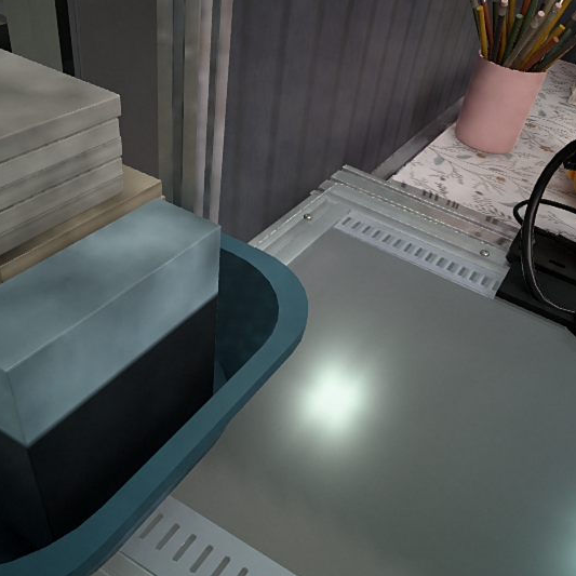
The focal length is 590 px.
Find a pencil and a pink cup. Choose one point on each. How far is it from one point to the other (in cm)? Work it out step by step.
Pencil: at (573, 41), depth ≈ 64.6 cm
Pink cup: at (500, 117), depth ≈ 70.9 cm
Gap in the image plane ≈ 8.2 cm
Depth gap = 70.9 - 64.6 = 6.3 cm
Total distance = sqrt(gap in the image plane^2 + depth gap^2) = sqrt(8.2^2 + 6.3^2) = 10.3 cm
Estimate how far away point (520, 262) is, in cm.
55.0
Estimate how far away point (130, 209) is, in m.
0.29
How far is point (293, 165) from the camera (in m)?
0.55
